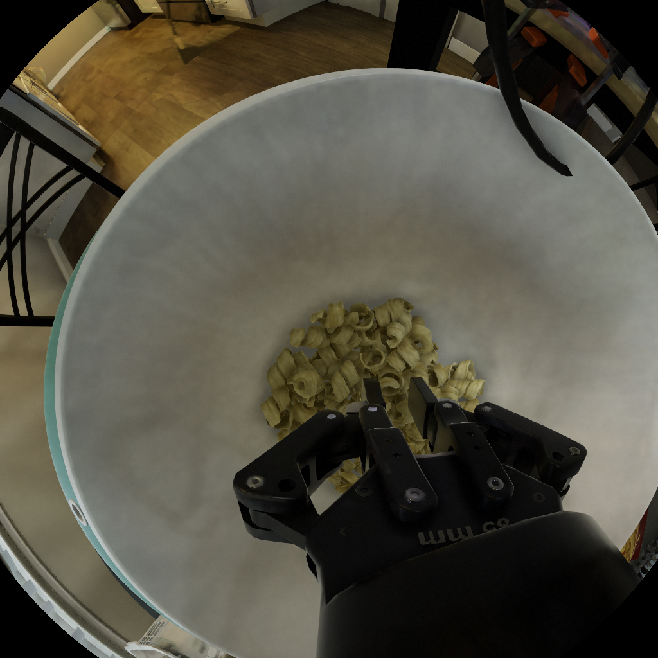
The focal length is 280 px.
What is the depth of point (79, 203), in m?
1.029
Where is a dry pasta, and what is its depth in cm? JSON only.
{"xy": [342, 385], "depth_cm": 18.8}
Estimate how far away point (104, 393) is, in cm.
8.1
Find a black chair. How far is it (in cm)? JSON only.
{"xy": [19, 320], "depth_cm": 36.0}
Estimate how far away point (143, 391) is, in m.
0.101
